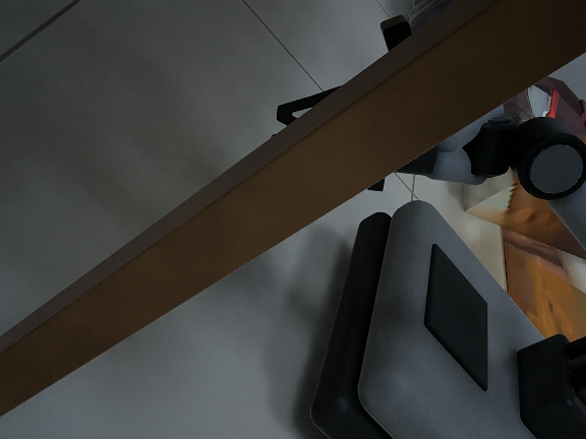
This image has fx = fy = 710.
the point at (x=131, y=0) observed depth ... 1.20 m
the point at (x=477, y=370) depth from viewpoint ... 1.04 m
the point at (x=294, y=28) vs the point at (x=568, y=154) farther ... the point at (x=294, y=28)
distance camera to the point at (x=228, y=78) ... 1.32 m
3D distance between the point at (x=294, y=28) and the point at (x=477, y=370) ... 0.96 m
